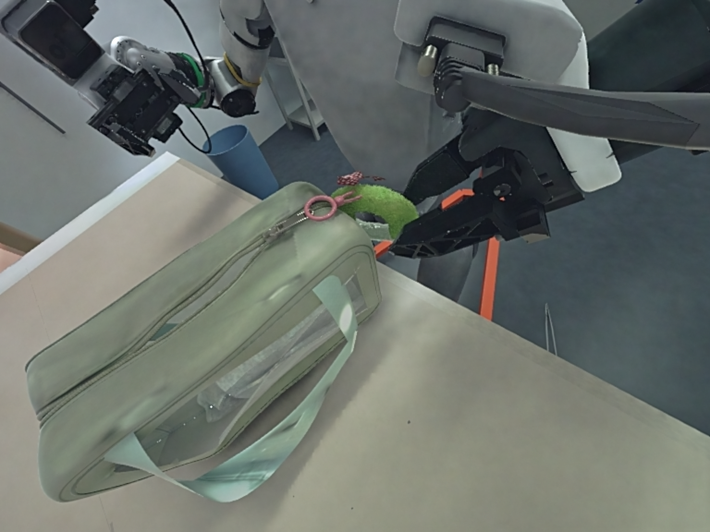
What's the range from the camera to the green pouch seen at (262, 325)?
The green pouch seen at (262, 325) is at a depth of 141 millimetres.
Of the spot at pixel (311, 469) and the spot at pixel (512, 230), which sits deeper in the scene?
Between the spot at pixel (512, 230) and the spot at pixel (311, 469), the one that lies farther from the camera is the spot at pixel (311, 469).
Need to know how much deeper the spot at pixel (395, 47) is than the spot at pixel (499, 201).
The additional distance from the camera to the spot at pixel (395, 47), beyond the spot at pixel (499, 201), is 80 millimetres.
The spot at pixel (642, 42) or the spot at pixel (79, 223): which one is nearer the camera?
Looking at the spot at pixel (642, 42) and the spot at pixel (79, 223), what sits nearer the lens is the spot at pixel (642, 42).
How far back from the lens is the spot at pixel (532, 38)?
The spot at pixel (532, 38) appears at a camera distance of 67 millimetres.
I want to know how far the spot at pixel (499, 201) is from the green pouch seen at (262, 325).
Taking depth into account, the spot at pixel (499, 201) and the green pouch seen at (262, 325) are 147 millimetres apart.
